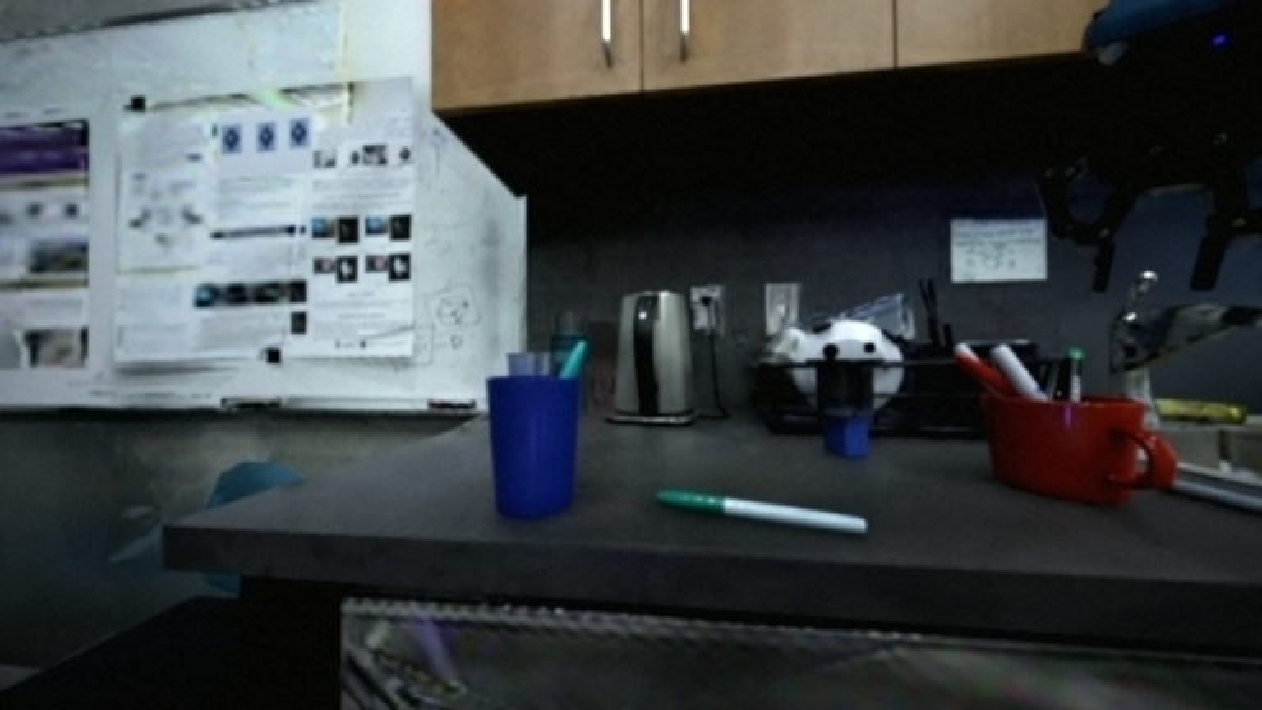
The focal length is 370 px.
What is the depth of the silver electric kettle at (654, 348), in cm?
63.3
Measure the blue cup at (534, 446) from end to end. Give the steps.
True size ~ 12.2 cm
Edge pixels: (534, 374), (534, 518)
Apparent size = 518 - 374 = 144 px
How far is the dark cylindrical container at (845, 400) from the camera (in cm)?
43.3
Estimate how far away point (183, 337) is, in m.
1.118
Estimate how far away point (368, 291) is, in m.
1.048
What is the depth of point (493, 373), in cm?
100.4
